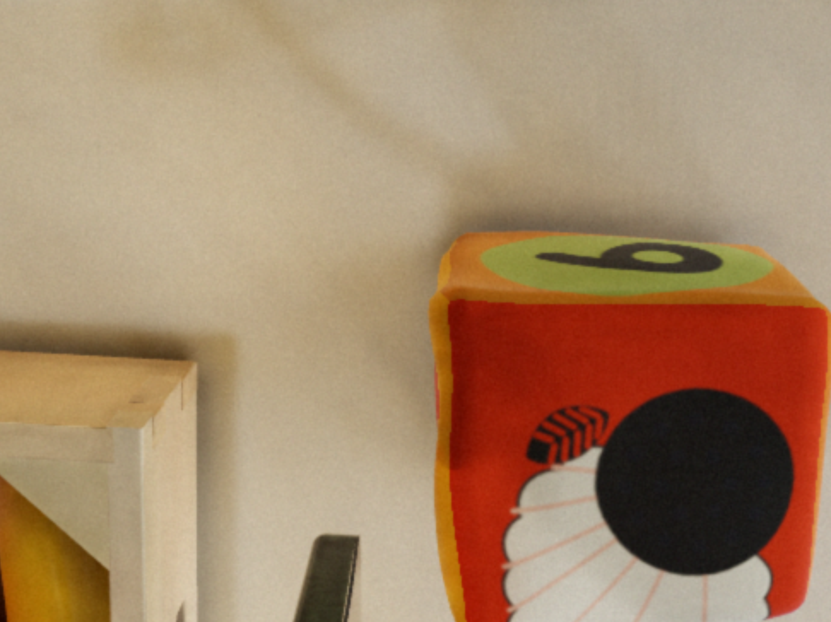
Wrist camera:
For alignment with point (430, 588), would you move the gripper left or right?
A: left B: right
A
If we only count the gripper's forward direction, how far is point (452, 183) from the fingertips?
A: 120 mm B: 50 mm C: 77 mm D: 188 mm
A
From the wrist camera, does point (452, 183) show up left or right of the gripper?
A: left B: right
A
